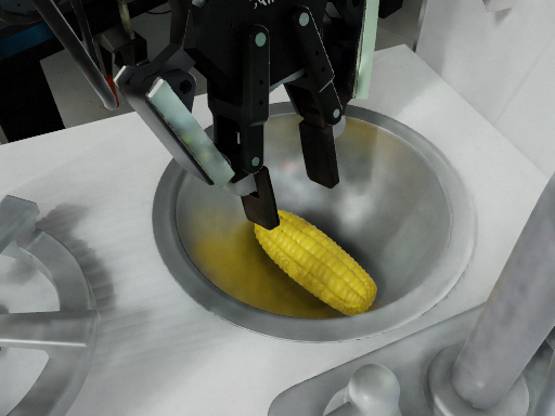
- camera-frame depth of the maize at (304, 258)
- 31.8 cm
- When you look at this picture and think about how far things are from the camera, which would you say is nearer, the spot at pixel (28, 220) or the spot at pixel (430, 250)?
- The spot at pixel (28, 220)
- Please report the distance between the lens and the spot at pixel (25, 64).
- 65.0 cm
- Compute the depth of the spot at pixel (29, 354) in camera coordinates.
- 23.9 cm
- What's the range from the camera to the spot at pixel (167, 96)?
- 22.4 cm
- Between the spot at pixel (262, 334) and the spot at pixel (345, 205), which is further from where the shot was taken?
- The spot at pixel (345, 205)
